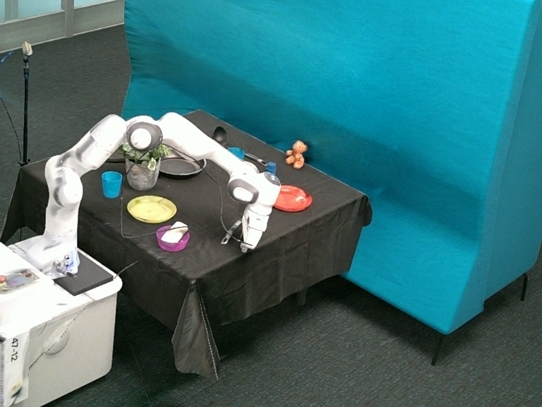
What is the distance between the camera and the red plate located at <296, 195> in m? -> The z-distance from the camera to the red plate located at <296, 195> is 4.26 meters.
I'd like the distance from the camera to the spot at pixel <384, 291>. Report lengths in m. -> The spot at pixel <384, 291> has a depth from the camera of 4.36 meters.
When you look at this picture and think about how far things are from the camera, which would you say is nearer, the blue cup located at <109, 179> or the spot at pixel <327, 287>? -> Out of the blue cup located at <109, 179> and the spot at pixel <327, 287>, closest to the camera is the blue cup located at <109, 179>.
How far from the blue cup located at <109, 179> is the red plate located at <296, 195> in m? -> The segment joining the red plate located at <296, 195> and the blue cup located at <109, 179> has a length of 0.74 meters.
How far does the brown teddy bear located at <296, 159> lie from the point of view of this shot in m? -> The z-distance from the camera to the brown teddy bear located at <296, 159> is 4.49 meters.
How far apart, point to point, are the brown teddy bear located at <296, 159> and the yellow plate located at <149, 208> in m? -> The distance of the brown teddy bear located at <296, 159> from the yellow plate located at <149, 208> is about 0.76 meters.
